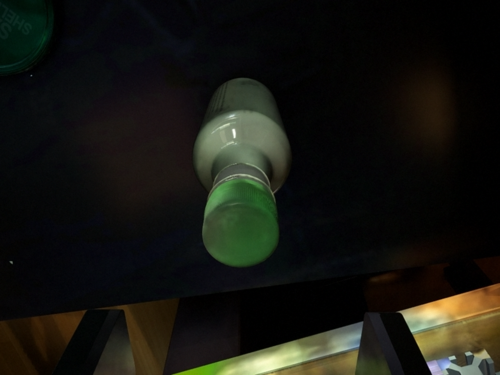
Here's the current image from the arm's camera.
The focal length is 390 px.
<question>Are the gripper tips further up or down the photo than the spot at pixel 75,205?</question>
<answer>Down.</answer>
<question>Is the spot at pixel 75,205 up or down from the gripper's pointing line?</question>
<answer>Down.</answer>
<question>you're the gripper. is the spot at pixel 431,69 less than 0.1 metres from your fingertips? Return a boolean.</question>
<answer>False</answer>
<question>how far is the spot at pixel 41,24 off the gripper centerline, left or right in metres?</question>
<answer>0.129 metres to the left.</answer>
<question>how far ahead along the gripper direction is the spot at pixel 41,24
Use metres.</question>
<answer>0.196 metres.</answer>
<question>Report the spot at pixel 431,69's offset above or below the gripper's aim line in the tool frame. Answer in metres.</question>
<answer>0.031 metres up.</answer>
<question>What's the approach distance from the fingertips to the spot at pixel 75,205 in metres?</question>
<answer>0.202 metres.</answer>
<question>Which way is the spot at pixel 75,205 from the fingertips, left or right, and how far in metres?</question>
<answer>0.135 metres to the left.</answer>
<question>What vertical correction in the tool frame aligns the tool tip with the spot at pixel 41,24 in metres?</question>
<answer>0.060 metres up.</answer>
